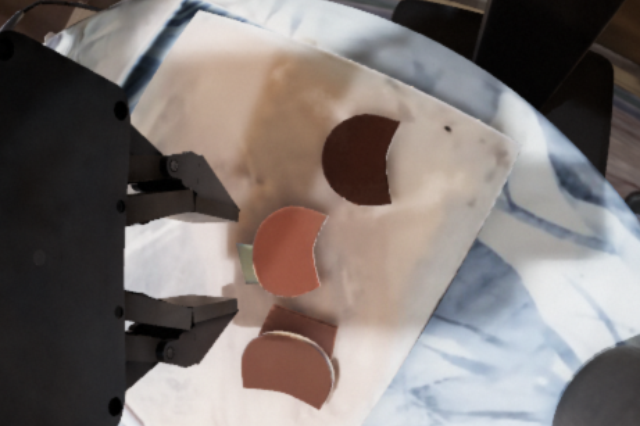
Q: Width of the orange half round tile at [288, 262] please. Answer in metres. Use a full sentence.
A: To fit around the orange half round tile at [288, 262], the fingers should spread 0.030m.
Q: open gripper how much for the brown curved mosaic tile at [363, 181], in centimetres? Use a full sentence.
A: The breadth of the brown curved mosaic tile at [363, 181] is about 3.2cm.
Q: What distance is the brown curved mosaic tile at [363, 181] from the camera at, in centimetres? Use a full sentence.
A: Relative to the camera, the brown curved mosaic tile at [363, 181] sits at a depth of 17.1cm.
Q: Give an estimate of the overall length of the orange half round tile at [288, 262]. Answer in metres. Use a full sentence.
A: The true length of the orange half round tile at [288, 262], not its pixel size, is 0.044m.
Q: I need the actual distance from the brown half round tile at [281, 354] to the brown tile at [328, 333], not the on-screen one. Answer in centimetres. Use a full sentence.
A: The actual distance between the brown half round tile at [281, 354] and the brown tile at [328, 333] is close to 2.6cm.
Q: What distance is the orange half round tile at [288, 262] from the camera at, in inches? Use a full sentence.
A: From the viewpoint of this photo, the orange half round tile at [288, 262] is 6.7in away.
